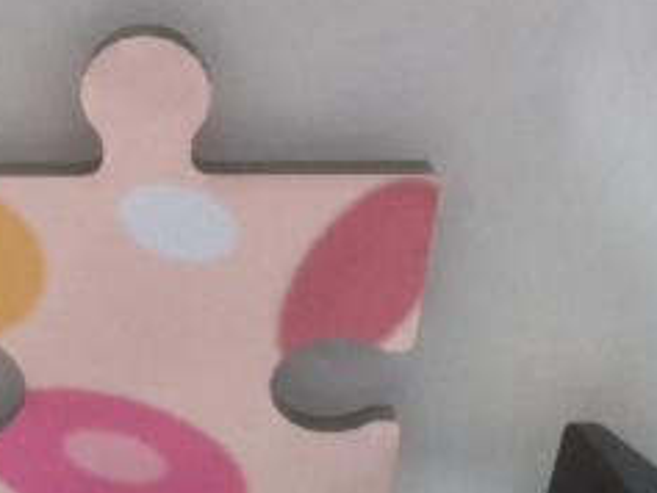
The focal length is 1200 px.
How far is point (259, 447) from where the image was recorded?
0.376 feet

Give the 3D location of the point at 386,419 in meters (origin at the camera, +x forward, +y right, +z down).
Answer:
(0.115, 0.005, 0.016)

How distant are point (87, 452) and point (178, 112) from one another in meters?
0.038

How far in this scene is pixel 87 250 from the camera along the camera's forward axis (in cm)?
10.0

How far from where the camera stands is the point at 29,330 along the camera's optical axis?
10.4 cm

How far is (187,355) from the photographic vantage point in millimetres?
108

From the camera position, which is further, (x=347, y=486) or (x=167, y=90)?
(x=347, y=486)

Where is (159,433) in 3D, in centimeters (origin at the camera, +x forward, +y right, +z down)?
(11.3, -1.6, 1.8)

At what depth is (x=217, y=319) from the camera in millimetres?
106

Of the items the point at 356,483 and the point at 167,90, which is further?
the point at 356,483

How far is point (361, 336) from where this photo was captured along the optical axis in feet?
0.355

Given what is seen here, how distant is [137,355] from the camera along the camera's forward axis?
10.7cm

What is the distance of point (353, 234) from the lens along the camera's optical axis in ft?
0.335

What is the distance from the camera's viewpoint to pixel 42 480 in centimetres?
11.5

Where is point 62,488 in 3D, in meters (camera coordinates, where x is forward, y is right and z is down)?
(0.116, -0.026, 0.024)

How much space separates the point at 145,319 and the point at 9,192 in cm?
1.7

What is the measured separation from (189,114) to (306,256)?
1.7cm
